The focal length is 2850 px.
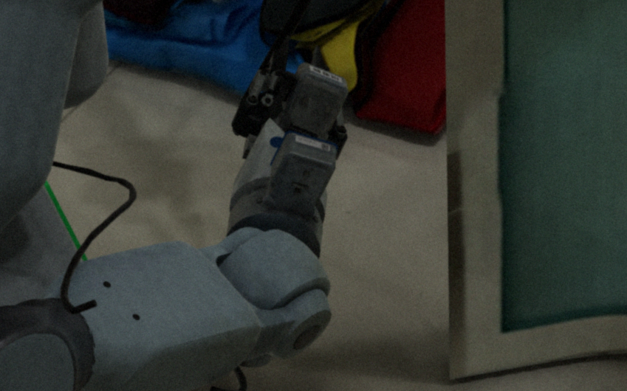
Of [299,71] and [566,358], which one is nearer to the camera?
[299,71]

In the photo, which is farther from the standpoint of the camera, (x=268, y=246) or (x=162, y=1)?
(x=162, y=1)

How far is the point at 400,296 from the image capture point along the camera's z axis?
103.91 inches

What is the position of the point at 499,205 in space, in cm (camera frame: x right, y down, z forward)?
(15.8, 0.8, 242.0)

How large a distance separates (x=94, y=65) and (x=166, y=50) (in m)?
0.697

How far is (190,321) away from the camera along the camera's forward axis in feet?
6.688

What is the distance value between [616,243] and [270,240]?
0.424 m

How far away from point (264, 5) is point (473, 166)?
19.45 inches

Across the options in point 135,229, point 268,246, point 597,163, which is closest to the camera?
point 268,246

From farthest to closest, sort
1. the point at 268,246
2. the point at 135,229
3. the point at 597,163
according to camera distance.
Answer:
the point at 135,229
the point at 597,163
the point at 268,246

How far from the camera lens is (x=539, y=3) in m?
2.286

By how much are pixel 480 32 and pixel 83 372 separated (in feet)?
1.668

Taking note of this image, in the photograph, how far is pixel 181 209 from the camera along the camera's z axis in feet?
9.003

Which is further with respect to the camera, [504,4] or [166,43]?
[166,43]

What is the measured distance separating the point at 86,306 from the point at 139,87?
3.225 feet

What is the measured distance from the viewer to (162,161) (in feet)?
9.180

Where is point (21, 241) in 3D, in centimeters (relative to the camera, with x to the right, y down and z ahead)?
(-23.9, 3.8, 233.2)

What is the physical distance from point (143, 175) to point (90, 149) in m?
0.069

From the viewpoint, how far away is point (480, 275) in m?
2.468

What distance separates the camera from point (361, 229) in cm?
271.2

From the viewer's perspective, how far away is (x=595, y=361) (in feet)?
8.412

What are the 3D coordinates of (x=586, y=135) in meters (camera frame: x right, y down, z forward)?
(0.228, -0.050, 2.387)

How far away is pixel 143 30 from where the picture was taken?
289.4 cm
